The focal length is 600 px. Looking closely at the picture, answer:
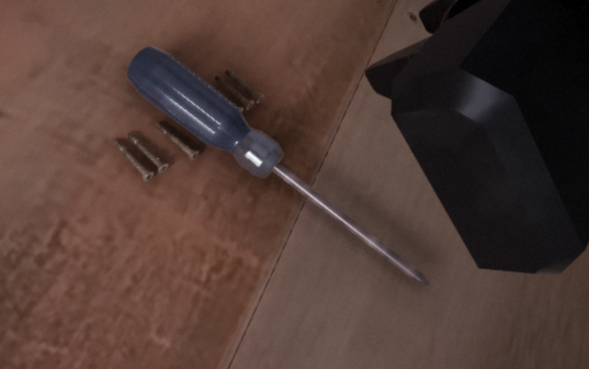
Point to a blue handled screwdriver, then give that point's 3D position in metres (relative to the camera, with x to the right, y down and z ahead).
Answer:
(262, 158), at (-0.017, -0.014, 0.326)

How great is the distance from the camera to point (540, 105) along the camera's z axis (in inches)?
5.00

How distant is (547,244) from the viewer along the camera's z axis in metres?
0.14

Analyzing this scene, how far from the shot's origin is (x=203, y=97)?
0.33 metres

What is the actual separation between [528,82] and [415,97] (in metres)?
0.02

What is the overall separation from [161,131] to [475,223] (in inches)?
8.97

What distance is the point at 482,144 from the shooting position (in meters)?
0.13

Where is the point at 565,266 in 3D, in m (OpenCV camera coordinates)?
(0.065, 0.020, 0.145)

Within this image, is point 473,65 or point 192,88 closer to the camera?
point 473,65

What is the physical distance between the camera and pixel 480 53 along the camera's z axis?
0.13 m

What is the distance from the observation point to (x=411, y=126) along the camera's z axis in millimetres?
136

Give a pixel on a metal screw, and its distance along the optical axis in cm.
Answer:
[140,146], 32.8 cm

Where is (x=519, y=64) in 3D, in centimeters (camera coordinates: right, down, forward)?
(4.7, -2.5, 12.6)

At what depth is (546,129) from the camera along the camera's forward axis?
12.8 cm

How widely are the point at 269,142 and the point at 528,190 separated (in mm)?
211

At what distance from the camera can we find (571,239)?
0.14 metres

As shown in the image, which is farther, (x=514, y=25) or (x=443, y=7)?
(x=443, y=7)

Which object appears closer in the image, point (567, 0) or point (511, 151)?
point (511, 151)
